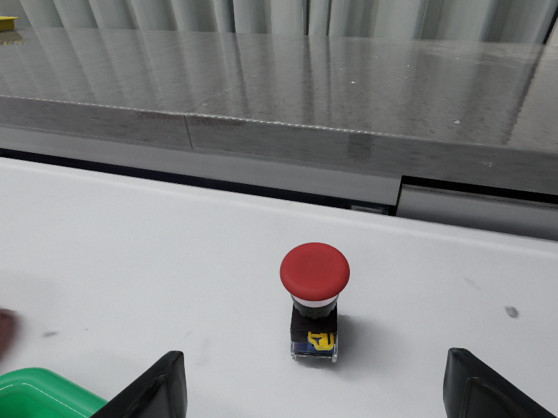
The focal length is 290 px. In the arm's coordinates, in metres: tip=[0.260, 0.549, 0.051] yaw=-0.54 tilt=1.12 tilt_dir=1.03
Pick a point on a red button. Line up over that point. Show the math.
Red button: at (314, 294)
Going straight down, the gripper lands: below the picture
Gap right in the picture ≈ 0.000 m
Gap up in the picture ≈ 0.048 m
Picture right, in the arm's axes = (cos(yaw), sin(yaw)) = (cos(-0.54), sin(-0.54)) = (0.858, -0.514)
Picture up, in the arm's axes = (-sin(yaw), cos(yaw)) = (0.514, 0.858)
Move = gap right · picture right + gap up · picture up = 0.000 · (0.858, -0.514) + 0.048 · (0.514, 0.858) = (0.025, 0.041) m
New position = tip + move = (0.260, 0.549) + (0.025, 0.041) = (0.285, 0.590) m
Length of the move = √(0.025² + 0.041²) = 0.048 m
Lined up before moving (within 0.02 m)? 0.048 ≥ 0.02, so no
